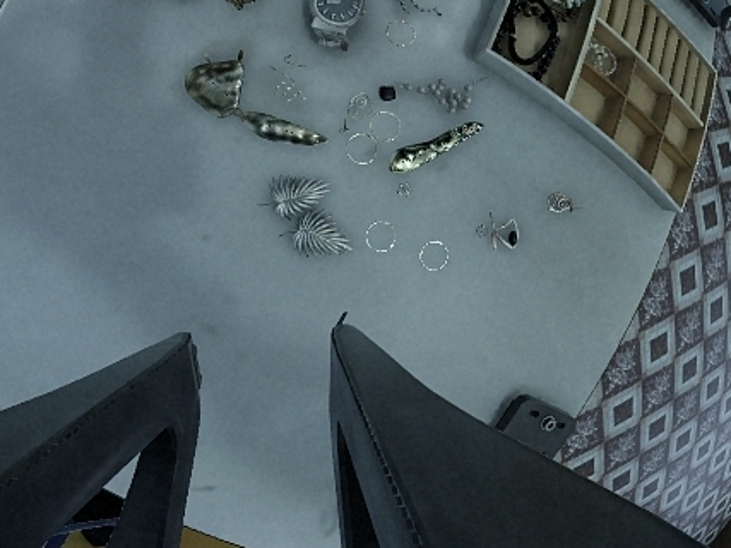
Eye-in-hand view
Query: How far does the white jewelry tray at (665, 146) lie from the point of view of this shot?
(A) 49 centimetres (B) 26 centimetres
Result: (B)
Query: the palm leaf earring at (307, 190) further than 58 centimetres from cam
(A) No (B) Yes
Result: (A)
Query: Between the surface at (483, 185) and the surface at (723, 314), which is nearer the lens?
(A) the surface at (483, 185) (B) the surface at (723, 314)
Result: (A)
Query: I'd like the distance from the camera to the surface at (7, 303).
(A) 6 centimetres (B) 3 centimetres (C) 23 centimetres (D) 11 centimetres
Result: (C)
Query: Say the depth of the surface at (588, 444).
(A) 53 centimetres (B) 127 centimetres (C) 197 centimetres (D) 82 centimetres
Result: (B)
